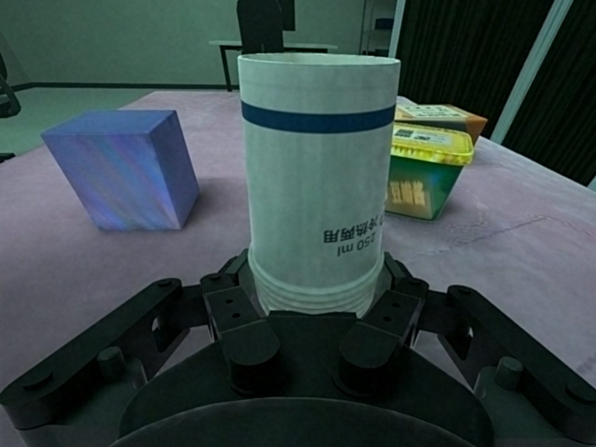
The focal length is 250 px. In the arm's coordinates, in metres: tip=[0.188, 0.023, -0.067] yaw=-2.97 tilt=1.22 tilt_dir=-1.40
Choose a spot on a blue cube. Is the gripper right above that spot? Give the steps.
Blue cube: pixel (130, 175)
Where the gripper would land: (315, 288)
Offset right in the image ≈ -0.139 m
Offset up in the image ≈ 0.061 m
Image right, in the arm's axes = (cos(yaw), sin(yaw)) = (cos(-2.97), sin(-2.97)) = (-0.985, -0.171)
Image up, in the arm's axes = (-sin(yaw), cos(yaw)) = (0.171, -0.985)
Move = offset right × image right + offset up × image up = -0.139 × (-0.985, -0.171) + 0.061 × (0.171, -0.985) = (0.147, -0.036) m
Goal = tip + move = (0.188, 0.023) + (0.147, -0.036) = (0.335, -0.013) m
Distance to move = √(0.147² + (-0.036)²) = 0.151 m
Lined up (within 0.02 m)? 0.151 ≥ 0.02, so no
